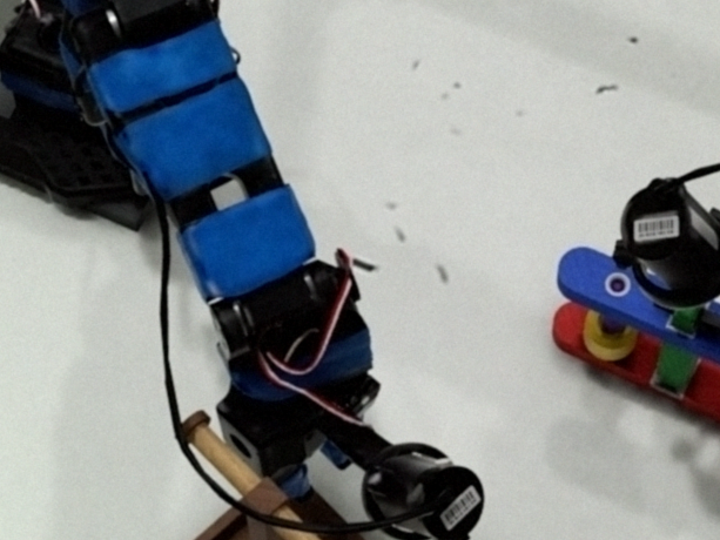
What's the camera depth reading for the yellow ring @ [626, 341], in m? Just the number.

1.58

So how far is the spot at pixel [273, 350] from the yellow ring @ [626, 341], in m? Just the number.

0.23

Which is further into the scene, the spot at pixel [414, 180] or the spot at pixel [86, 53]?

spot at pixel [414, 180]

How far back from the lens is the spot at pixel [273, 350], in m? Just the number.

1.41

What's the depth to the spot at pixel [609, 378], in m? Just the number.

1.61

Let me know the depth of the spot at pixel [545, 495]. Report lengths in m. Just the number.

1.58

